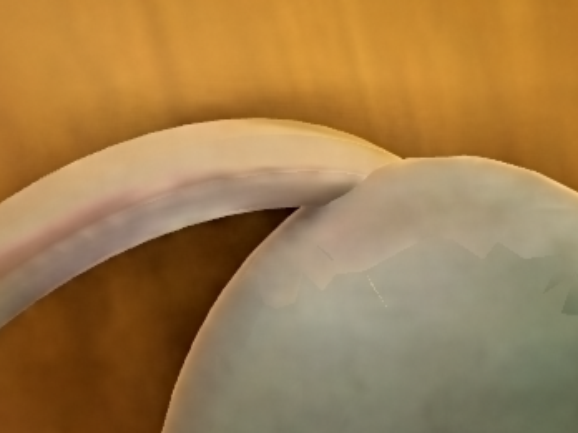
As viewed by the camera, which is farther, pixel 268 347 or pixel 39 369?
pixel 39 369

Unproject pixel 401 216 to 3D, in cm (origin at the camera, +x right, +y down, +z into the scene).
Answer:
(0.9, 0.0, 8.0)

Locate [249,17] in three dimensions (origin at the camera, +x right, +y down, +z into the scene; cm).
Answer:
(-0.4, -2.1, 10.7)

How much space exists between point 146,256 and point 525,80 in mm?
47

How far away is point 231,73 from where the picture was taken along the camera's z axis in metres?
0.109

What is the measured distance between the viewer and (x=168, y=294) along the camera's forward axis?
0.117m

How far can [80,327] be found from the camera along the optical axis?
11.8 cm

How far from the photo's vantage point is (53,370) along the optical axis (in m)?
0.120

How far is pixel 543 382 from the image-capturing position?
7.4 cm

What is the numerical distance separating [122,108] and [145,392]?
0.035 meters

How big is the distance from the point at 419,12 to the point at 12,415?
68 mm

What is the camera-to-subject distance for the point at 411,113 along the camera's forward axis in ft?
0.359

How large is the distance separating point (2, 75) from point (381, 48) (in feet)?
0.134

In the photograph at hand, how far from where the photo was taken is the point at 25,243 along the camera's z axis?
84mm

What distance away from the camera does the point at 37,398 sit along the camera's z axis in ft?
0.399
